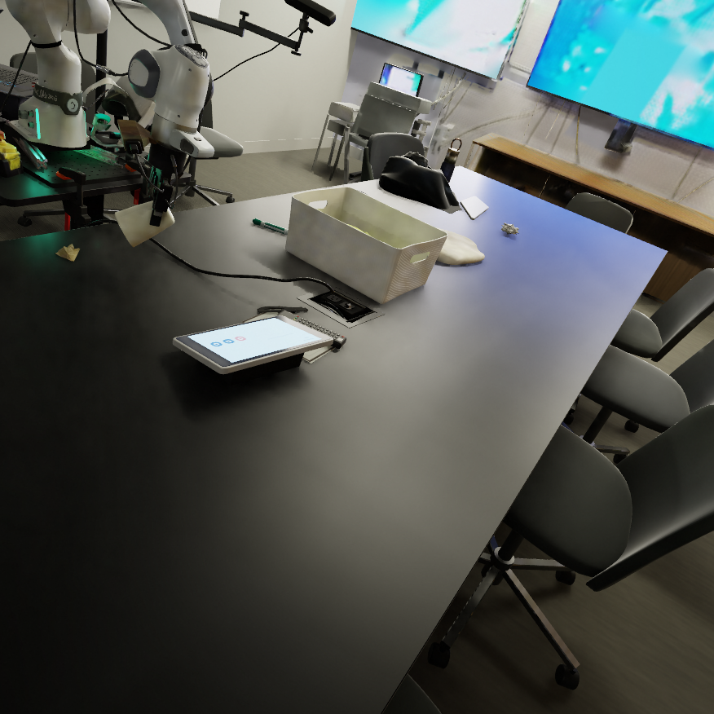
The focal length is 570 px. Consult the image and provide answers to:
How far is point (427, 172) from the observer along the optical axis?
2539 mm

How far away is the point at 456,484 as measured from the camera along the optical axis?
101.3 centimetres

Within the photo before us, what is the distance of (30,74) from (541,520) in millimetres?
2152

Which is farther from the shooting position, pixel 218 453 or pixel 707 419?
pixel 707 419

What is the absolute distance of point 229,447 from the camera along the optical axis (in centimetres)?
93.3

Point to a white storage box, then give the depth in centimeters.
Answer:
(334, 246), 155.7 centimeters

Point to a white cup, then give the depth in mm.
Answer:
(137, 218), 1235 mm

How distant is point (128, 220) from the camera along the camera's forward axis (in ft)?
4.04

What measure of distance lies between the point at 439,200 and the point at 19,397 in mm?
2002

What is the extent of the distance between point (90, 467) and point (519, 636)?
1370 millimetres

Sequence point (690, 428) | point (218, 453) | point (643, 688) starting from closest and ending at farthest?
1. point (218, 453)
2. point (690, 428)
3. point (643, 688)

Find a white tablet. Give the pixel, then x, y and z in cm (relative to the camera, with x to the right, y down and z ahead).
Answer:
(266, 347), at (-17.4, -1.8, 108.5)

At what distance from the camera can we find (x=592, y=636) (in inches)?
67.99

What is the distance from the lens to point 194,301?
1.29 metres

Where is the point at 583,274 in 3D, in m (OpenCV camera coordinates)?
(0.881, -0.322, 2.270)

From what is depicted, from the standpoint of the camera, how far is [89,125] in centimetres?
200.2

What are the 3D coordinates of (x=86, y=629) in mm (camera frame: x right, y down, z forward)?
(-305, 308, 628)

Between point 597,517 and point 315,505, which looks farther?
point 597,517

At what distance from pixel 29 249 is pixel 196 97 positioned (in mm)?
527

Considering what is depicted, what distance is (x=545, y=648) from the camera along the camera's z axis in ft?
5.41
